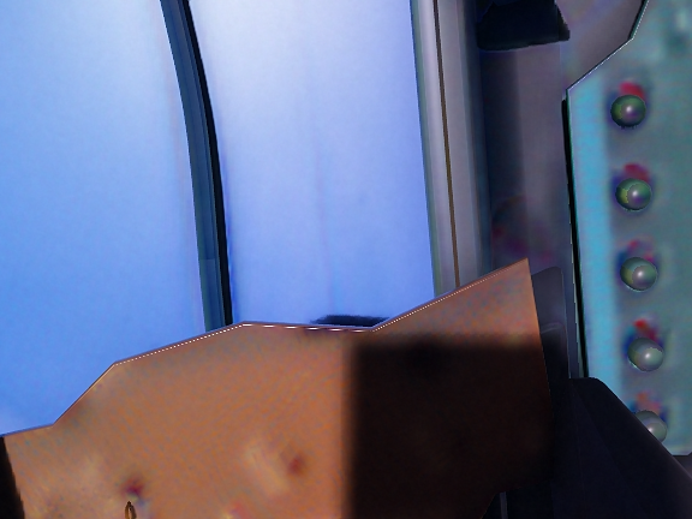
How far does the camera sit from the dark grey cable at x=195, y=101? (in cm) Digits only.

14.7

Estimate the camera's range to the spot at x=499, y=340. (in cm) Digits only.

9.8

Work out how far the spot at x=335, y=148 is from the dark grey cable at x=195, y=101. (in cm) Digits only.

2.5

Relative to the camera, is the spot at x=483, y=494 nearer than the spot at x=84, y=385?

Yep

